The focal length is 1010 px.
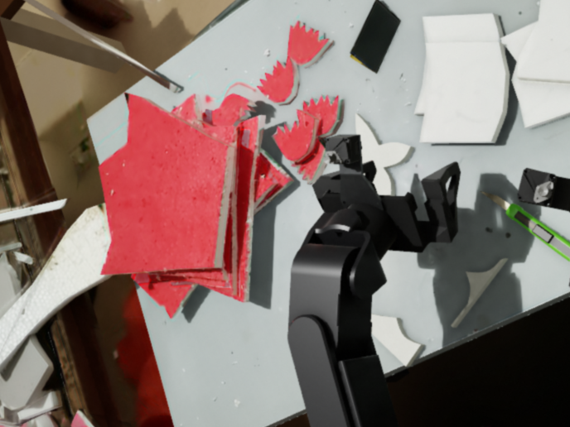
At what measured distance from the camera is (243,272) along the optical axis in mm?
1214

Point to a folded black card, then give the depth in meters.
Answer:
(369, 38), 1.188 meters

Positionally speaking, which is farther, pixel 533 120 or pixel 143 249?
pixel 143 249

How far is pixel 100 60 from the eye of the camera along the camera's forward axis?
7.032ft

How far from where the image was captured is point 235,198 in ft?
4.036

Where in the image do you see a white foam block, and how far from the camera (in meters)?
[467, 79], 1.088 meters

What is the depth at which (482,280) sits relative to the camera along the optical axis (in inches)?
41.91

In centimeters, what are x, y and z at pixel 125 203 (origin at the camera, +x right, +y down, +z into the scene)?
(-20.5, -1.3, 129.0)

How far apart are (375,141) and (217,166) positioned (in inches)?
7.52

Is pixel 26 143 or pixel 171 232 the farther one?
pixel 26 143

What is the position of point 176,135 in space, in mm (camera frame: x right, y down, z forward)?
(-135, -97, 1248)

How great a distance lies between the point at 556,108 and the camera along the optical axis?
3.396ft

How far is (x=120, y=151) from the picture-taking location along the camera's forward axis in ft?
4.283

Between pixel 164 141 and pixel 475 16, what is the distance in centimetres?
41.1

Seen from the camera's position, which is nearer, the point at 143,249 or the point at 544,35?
the point at 544,35

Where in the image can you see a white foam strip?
(82, 242)

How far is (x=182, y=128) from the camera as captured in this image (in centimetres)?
124.3

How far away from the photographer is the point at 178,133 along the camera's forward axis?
4.088 feet

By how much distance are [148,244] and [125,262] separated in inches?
1.77

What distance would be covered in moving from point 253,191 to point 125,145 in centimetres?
19.4
